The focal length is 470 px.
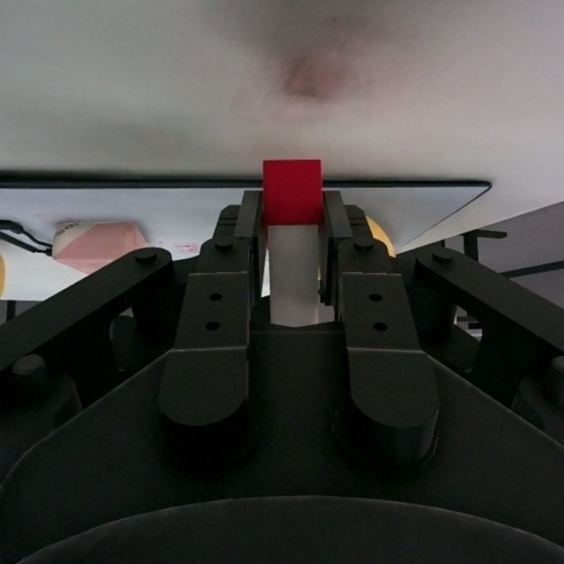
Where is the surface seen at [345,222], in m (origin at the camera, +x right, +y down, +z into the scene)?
(0.018, -0.017, 0.132)

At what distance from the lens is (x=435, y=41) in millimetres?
138

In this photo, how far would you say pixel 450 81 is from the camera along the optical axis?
6.25 inches

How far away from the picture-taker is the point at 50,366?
89 millimetres

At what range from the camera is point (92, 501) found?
6.1 centimetres

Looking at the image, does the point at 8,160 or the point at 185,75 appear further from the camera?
the point at 8,160

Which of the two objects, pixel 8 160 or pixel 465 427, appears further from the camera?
pixel 8 160

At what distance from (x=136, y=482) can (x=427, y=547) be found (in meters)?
0.04

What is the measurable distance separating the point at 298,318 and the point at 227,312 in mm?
56

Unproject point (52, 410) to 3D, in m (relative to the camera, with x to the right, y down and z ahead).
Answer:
(-0.040, 0.022, 0.082)

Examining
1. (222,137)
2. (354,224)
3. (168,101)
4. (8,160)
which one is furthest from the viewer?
(8,160)

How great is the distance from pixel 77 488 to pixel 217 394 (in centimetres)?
2.2

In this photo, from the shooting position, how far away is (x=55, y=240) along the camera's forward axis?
303 millimetres

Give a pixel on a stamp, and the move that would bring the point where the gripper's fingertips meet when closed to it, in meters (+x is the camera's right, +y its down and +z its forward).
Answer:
[290, 286], offset (-0.001, 0.020, -0.015)

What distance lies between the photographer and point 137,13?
0.13 m

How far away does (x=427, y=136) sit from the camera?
20.0 centimetres

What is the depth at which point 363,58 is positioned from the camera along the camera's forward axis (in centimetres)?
14.6

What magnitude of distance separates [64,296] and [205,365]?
46 millimetres
